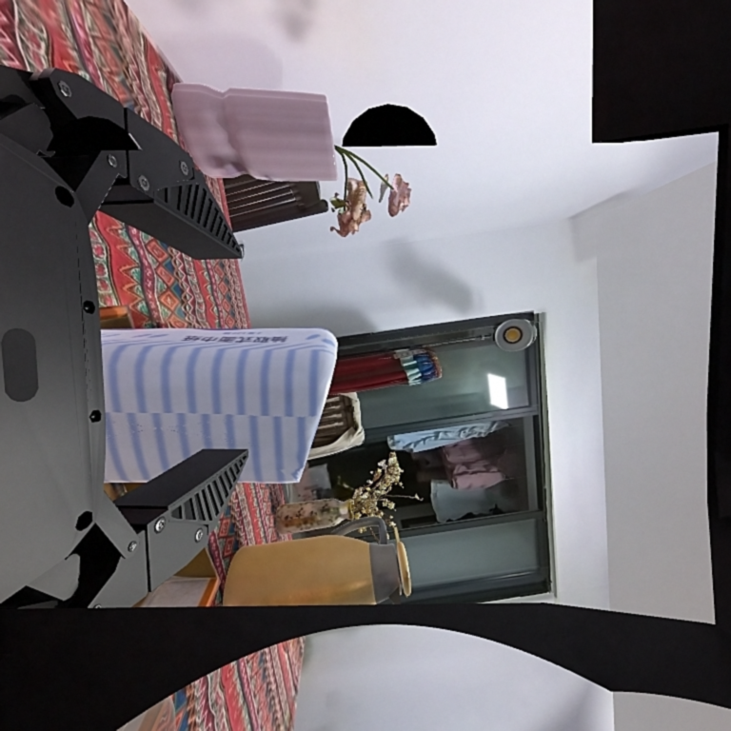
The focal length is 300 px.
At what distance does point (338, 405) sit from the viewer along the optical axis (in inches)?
69.23

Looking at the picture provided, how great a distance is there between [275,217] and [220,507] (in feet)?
3.939

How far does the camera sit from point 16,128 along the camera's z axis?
69mm

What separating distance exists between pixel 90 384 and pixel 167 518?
70mm

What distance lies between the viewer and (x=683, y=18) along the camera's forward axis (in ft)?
0.043

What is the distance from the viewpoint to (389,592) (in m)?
0.496

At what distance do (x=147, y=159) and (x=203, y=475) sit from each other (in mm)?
126

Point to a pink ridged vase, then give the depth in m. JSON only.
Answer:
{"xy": [266, 150], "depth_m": 0.562}

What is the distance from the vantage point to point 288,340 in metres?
0.231

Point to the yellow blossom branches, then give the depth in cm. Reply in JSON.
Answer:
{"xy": [366, 500], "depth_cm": 80.6}

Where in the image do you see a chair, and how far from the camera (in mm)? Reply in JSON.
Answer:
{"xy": [343, 411], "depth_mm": 1774}

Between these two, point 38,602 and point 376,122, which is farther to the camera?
point 38,602

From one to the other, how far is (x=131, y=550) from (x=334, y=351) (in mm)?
164

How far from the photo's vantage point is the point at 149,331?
0.799 feet

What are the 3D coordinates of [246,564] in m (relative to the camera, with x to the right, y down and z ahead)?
(-0.196, 0.329, 0.503)

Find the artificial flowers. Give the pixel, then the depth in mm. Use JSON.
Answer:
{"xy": [353, 213], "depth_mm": 734}

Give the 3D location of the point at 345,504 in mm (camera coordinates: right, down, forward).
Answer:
(-50, 355, 775)

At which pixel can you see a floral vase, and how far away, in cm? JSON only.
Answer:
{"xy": [293, 517], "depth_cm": 75.3}

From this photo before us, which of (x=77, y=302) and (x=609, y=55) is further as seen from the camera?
(x=77, y=302)

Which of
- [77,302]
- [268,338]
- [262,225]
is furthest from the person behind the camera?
[262,225]

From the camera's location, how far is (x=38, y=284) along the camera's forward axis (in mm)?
57

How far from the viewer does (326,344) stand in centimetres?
23.3
